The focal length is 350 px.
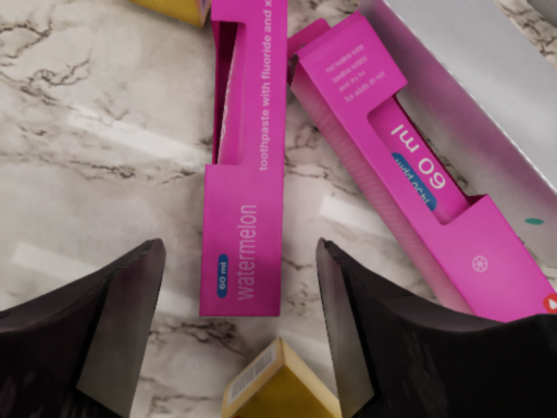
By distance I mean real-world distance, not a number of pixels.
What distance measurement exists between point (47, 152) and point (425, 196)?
0.604 feet

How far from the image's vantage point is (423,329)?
62 mm

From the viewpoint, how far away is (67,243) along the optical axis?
0.560ft

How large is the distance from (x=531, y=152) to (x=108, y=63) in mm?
202

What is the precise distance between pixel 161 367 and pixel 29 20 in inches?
7.34

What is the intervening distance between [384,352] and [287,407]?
80mm

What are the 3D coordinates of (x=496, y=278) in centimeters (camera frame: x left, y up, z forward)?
(-9.6, -3.0, 15.2)

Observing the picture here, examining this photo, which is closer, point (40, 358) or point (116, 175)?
point (40, 358)

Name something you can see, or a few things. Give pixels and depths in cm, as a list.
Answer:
- pink toothpaste box (246, 187): 14.2 cm

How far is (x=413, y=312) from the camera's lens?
7.5 centimetres

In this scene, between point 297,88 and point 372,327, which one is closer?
point 372,327

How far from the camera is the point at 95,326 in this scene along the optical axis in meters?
0.089

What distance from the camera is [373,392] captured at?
84mm

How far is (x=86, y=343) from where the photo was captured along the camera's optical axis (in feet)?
0.282

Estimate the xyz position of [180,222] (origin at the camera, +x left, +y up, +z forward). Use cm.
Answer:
(5.0, -0.7, 17.6)

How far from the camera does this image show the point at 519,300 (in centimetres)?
15.2

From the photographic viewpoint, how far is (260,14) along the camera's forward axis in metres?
0.145

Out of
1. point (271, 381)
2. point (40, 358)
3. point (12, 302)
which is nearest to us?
point (40, 358)
